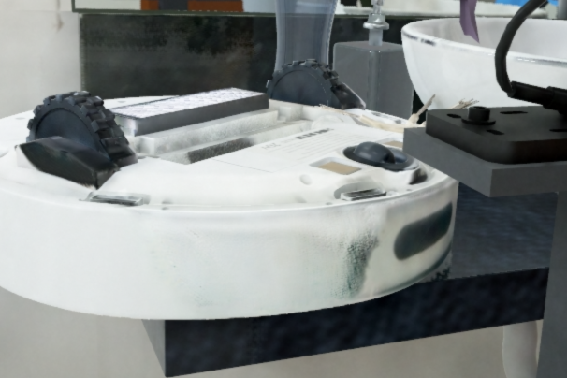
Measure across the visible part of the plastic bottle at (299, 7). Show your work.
Actual span ≈ 6.0 cm
Endpoints: (275, 7), (335, 7)
Span in pixels = 335 − 275 = 60 px
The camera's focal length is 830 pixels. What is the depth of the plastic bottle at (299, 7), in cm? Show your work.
Distance from the camera = focal length × actual span / span in pixels = 830 × 6.0 / 60 = 83.0 cm
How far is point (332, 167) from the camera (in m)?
0.509
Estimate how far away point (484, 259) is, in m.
0.583
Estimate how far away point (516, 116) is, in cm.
40.0
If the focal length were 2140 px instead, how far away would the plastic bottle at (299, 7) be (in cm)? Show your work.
Distance from the camera = focal length × actual span / span in pixels = 2140 × 6.0 / 60 = 214.0 cm
